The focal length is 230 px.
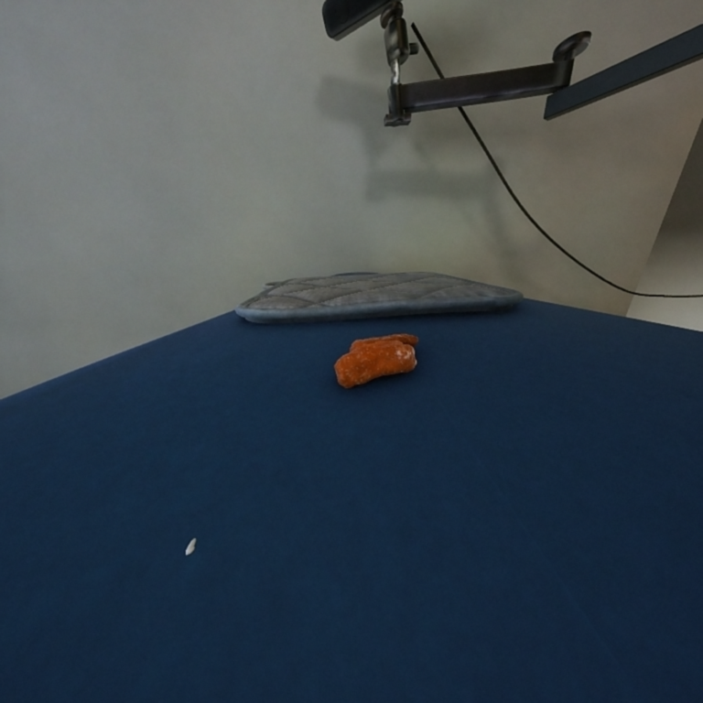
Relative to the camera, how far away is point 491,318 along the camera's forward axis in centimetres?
14.1

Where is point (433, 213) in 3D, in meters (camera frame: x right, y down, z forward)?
(0.167, -0.281, 0.469)

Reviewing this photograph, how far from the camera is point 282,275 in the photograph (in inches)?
18.97

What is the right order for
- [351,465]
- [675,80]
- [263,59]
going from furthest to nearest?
[675,80], [263,59], [351,465]

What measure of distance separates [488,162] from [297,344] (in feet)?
1.87

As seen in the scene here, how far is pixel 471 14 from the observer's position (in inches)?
14.40

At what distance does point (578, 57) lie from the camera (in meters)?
0.40

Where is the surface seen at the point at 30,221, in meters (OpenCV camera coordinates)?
(-0.562, -0.227, 0.404)

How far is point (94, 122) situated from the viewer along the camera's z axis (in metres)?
0.36

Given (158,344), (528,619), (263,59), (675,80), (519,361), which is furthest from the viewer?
(675,80)

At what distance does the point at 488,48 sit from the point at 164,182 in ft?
1.95

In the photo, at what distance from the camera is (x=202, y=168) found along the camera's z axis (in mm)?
402

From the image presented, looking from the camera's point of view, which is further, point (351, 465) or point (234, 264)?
point (234, 264)

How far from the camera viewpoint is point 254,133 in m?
0.39

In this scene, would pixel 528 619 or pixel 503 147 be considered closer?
pixel 528 619

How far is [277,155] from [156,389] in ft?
1.60

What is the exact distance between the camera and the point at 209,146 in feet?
1.28

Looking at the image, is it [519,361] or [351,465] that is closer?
[351,465]

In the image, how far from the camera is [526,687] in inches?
0.93

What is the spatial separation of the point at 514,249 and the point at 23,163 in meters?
0.91

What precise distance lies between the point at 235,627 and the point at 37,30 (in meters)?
0.71

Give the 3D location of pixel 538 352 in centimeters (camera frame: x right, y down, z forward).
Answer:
(7.7, 0.1, 9.4)

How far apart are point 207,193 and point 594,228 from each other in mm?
812
